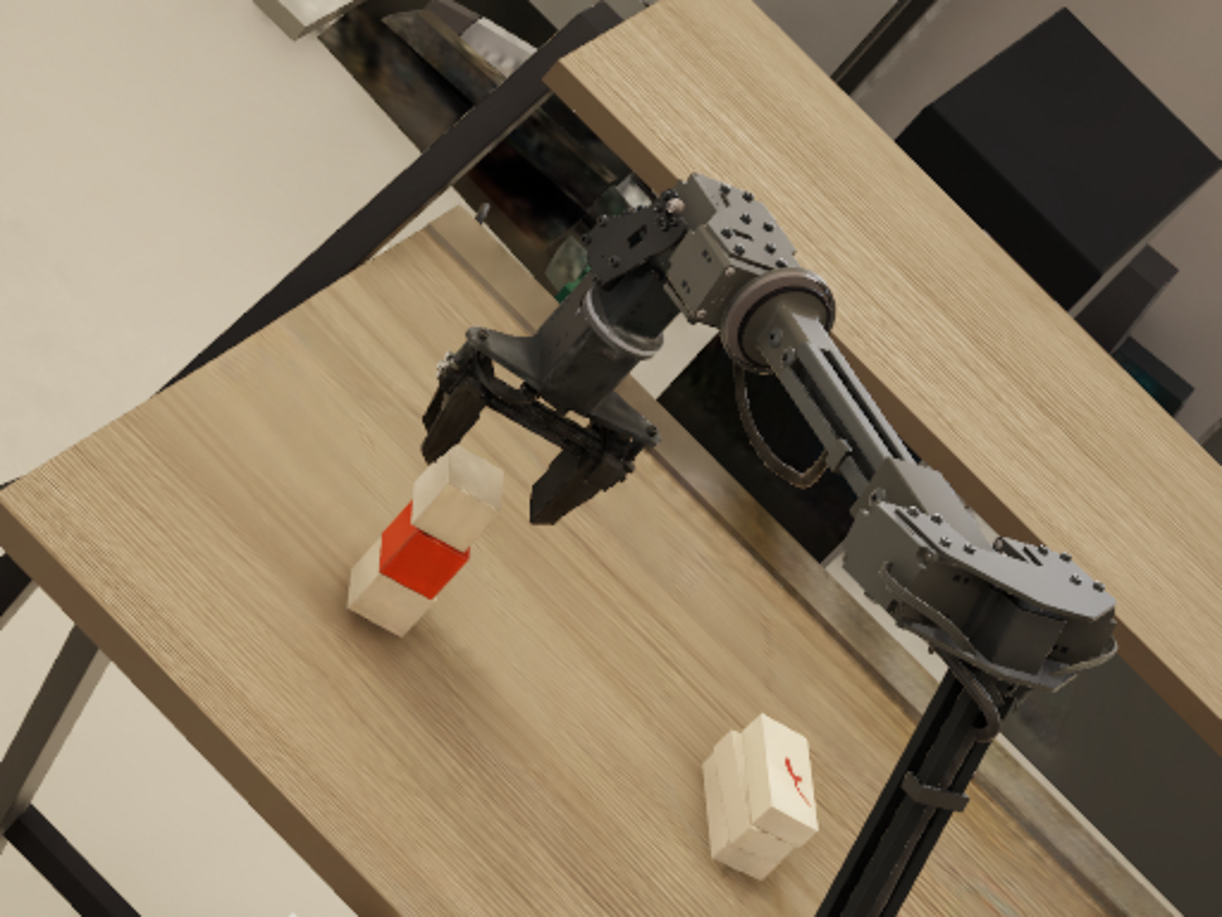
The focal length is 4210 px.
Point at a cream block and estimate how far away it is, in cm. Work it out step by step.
Position in the image: (466, 481)
Edge pixels: (435, 537), (479, 456)
Size in pixels = sqrt((479 - 435)^2 + (537 - 456)^2) = 92 px
Physical size ≈ 4.2 cm
Distance from the camera = focal length * physical size / size in pixels = 4210 * 4.2 / 92 = 192.2 cm
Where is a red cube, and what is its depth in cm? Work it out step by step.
Position in the image: (430, 562)
Edge pixels: (386, 528), (448, 580)
Size in pixels = sqrt((448 - 386)^2 + (580 - 528)^2) = 81 px
Physical size ≈ 3.9 cm
Distance from the camera = focal length * physical size / size in pixels = 4210 * 3.9 / 81 = 202.7 cm
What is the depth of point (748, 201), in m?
1.785
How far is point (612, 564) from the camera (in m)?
2.073
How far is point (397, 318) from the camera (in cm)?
210.1
